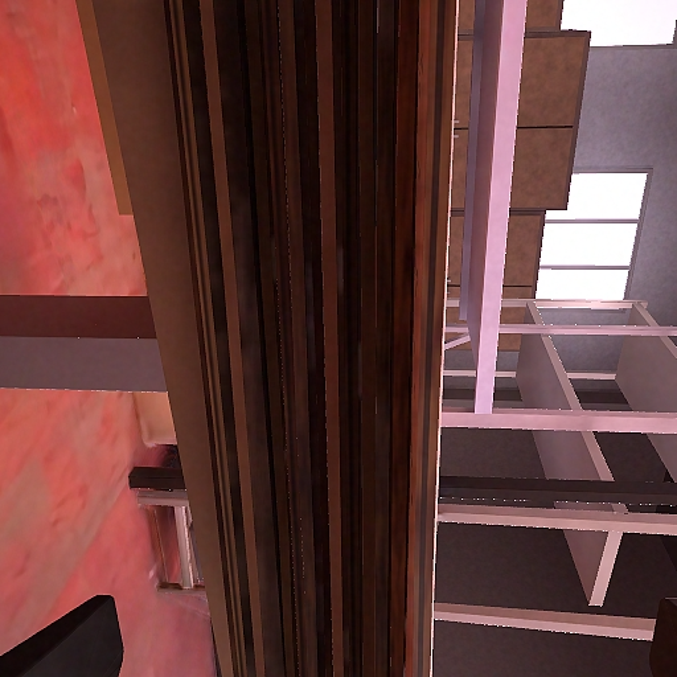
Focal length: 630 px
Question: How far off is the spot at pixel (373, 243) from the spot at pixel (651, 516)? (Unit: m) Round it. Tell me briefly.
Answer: My estimate is 2.0 metres.

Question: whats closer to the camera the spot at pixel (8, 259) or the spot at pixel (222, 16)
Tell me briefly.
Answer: Should be the spot at pixel (222, 16).

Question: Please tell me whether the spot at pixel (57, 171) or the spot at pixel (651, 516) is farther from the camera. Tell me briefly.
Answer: That would be the spot at pixel (651, 516).

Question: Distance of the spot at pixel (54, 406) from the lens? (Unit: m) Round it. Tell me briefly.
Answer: Around 1.5 metres.

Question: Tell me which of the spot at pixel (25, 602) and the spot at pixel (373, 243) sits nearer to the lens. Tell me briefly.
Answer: It looks like the spot at pixel (373, 243) is nearer.

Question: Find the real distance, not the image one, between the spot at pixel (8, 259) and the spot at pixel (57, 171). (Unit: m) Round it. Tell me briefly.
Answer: It comes to 0.3 metres.

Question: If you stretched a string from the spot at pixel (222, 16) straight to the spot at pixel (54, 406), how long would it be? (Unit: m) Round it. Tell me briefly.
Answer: Around 1.5 metres, point to point.

